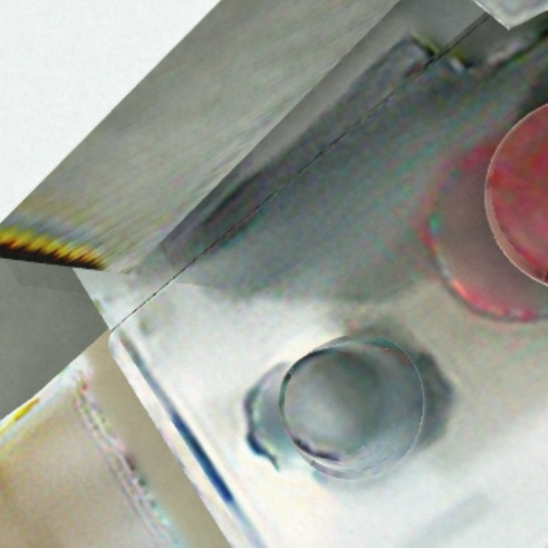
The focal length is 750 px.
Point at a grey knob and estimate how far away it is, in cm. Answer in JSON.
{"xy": [344, 414], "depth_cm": 14.7}
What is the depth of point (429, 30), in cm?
17.9
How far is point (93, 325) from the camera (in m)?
1.223
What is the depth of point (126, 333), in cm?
18.4
